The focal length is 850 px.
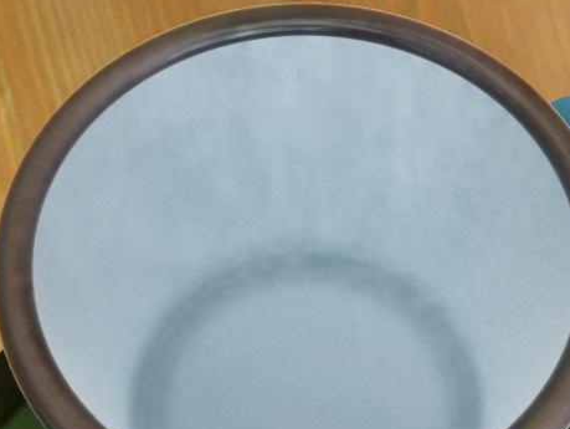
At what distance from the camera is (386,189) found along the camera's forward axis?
6.94 inches

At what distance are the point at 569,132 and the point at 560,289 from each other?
24 millimetres

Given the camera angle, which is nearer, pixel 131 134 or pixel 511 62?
pixel 131 134

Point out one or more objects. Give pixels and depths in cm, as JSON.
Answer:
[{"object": "blue mug", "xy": [324, 203], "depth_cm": 18.7}]

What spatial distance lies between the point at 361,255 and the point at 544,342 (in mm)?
70

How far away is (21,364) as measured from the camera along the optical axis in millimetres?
111

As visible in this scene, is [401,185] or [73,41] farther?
[73,41]

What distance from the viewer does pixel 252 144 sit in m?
0.17

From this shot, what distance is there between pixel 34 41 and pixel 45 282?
137 millimetres

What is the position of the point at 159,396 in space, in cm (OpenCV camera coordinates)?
(-2.8, 4.0, 18.8)

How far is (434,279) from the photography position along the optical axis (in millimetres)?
188

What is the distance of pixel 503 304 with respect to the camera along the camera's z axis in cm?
16.1

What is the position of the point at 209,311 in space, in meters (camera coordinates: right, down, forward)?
(-0.018, 0.023, 0.199)

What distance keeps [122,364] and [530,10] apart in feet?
0.48

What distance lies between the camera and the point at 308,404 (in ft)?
0.61

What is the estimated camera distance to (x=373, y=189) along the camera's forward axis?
0.18 m

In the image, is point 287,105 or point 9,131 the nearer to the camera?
point 287,105

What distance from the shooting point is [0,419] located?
12.7 cm
